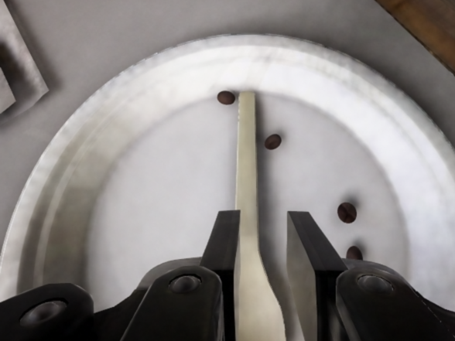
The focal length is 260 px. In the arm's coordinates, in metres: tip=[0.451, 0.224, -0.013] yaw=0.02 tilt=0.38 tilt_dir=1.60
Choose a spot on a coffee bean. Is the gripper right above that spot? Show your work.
Coffee bean: at (350, 216)
Spot straight below the gripper: (258, 235)
Offset right in the picture ≈ 0.046 m
Offset up in the picture ≈ 0.010 m
Picture right, in the arm's axes = (cos(yaw), sin(yaw)) = (cos(0.02), sin(0.02)) = (1.000, 0.020)
Picture up, in the arm's axes = (-sin(yaw), cos(yaw)) = (-0.020, 1.000)
Move = offset right × picture right + offset up × picture up = 0.046 × (1.000, 0.020) + 0.010 × (-0.020, 1.000) = (0.046, 0.011) m
Target = tip + move = (0.451, 0.224) + (0.046, 0.011) = (0.497, 0.235) m
Distance to move = √(0.046² + 0.011²) = 0.047 m
Lined up (within 0.02 m)? 0.047 ≥ 0.02, so no
